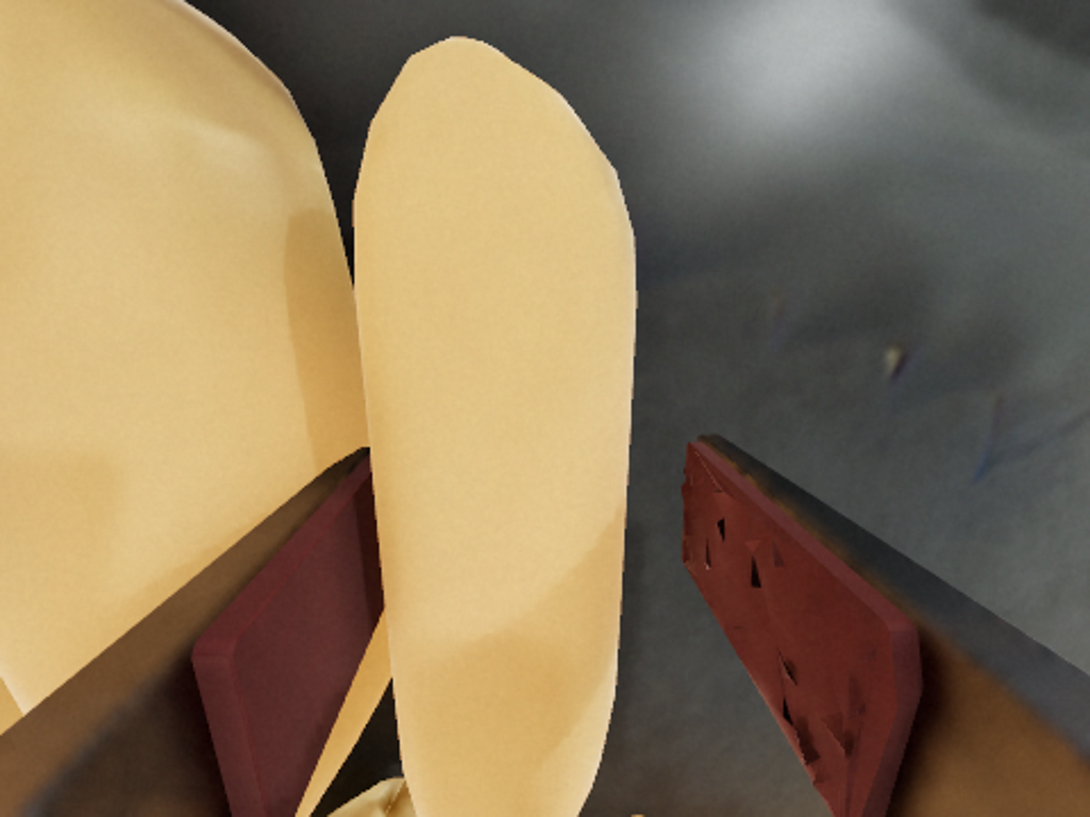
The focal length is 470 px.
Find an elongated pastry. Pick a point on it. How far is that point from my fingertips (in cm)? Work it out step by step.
Where the fingertips would meet: pixel (536, 507), depth ~ 7.8 cm
Elongated pastry: pixel (498, 255), depth ~ 4.7 cm
Ahead = object depth - fingertip depth = 4.7 - 7.8 = -3.1 cm
Right of the fingertips ~ -0.5 cm
Down from the fingertips ~ -3.2 cm
Distance = sqrt(ahead**2 + right**2 + down**2) = sqrt((-3.1)**2 + (-0.5)**2 + (-3.2)**2) = 4.5 cm
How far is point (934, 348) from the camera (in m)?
0.11
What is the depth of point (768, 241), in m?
0.10
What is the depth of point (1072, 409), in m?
0.12
